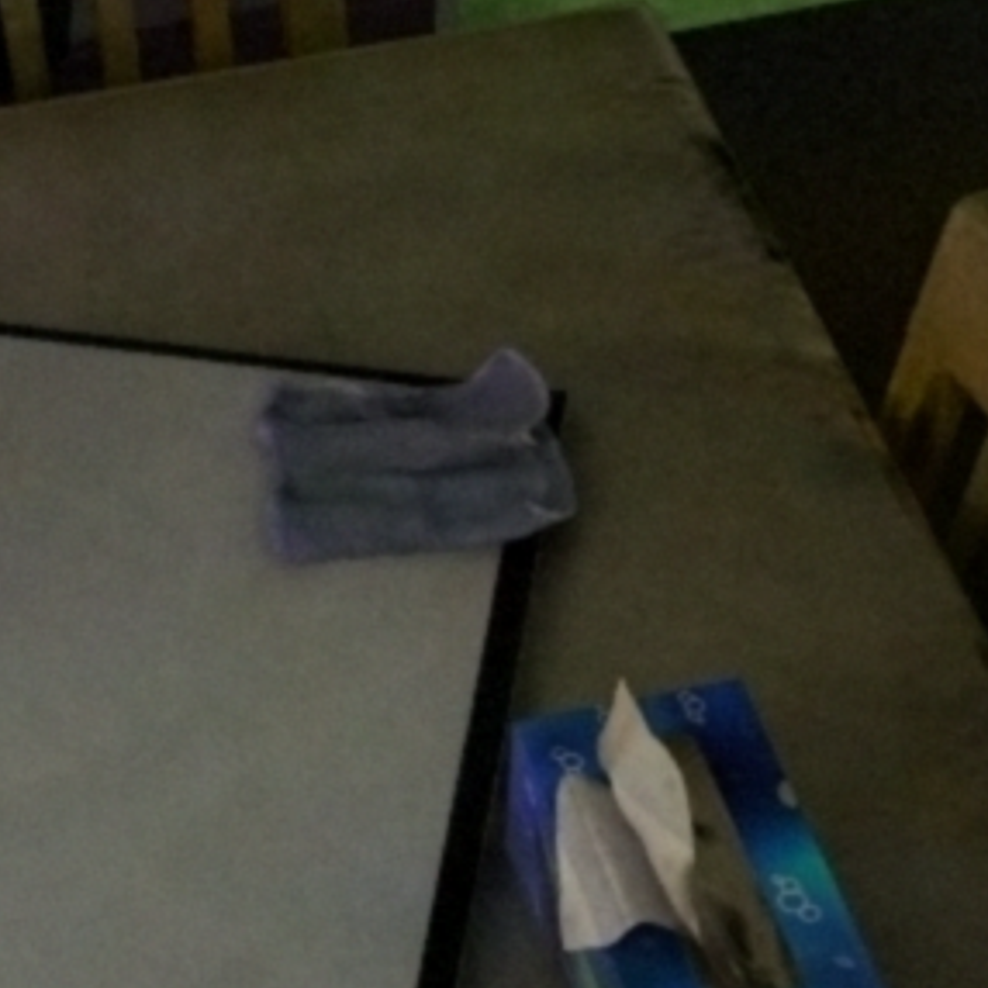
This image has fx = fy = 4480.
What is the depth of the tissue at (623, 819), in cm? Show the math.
Physical span ≈ 11.8 cm
Opposite edges: (616, 691), (630, 929)
Span in the image = √((630 − 616)² + (929 − 691)²) = 238 px
Depth = focal length × physical span ÷ span in the image = 4480 × 11.8 ÷ 238 = 222.1 cm
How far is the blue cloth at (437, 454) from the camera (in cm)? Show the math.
Physical span ≈ 16.0 cm
Opposite edges: (273, 477), (558, 438)
Span in the image = √((558 − 273)² + (477 − 438)²) = 288 px
Depth = focal length × physical span ÷ span in the image = 4480 × 16.0 ÷ 288 = 248.9 cm
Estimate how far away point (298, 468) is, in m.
2.447
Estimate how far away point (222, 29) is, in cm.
282.7
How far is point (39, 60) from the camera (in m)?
2.815
